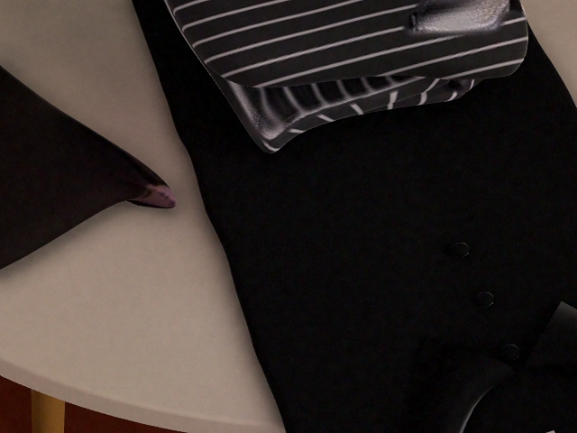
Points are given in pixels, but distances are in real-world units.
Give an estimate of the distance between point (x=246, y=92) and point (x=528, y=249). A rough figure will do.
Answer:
0.2 metres
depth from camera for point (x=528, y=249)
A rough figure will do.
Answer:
1.3 metres
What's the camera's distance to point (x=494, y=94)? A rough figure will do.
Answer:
1.4 metres
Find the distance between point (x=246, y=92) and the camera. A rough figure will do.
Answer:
1.4 metres
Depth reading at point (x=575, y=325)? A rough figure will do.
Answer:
1.3 metres
